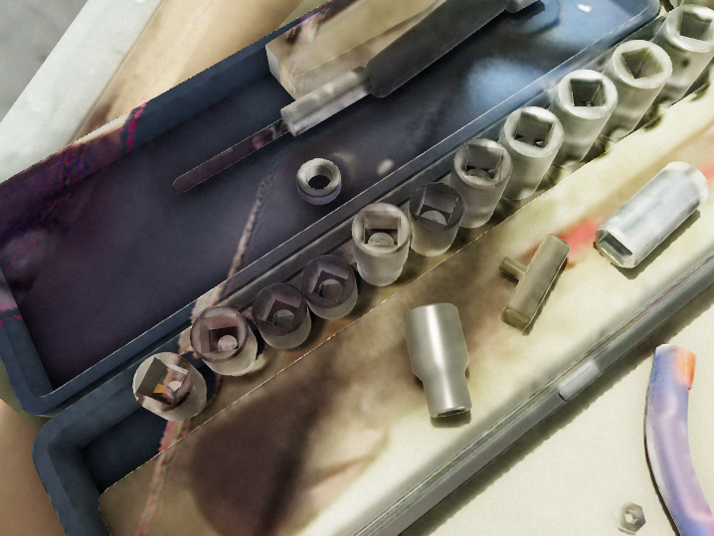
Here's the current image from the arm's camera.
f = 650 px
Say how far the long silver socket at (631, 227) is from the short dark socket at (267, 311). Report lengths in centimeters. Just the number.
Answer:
14.3
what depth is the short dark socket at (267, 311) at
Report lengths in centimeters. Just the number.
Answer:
24.9
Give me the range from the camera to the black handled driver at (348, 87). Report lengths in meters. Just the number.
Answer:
0.287
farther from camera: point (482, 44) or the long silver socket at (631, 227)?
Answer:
point (482, 44)
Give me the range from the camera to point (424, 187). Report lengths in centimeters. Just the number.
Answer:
25.5
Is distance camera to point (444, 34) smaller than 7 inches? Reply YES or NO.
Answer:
NO
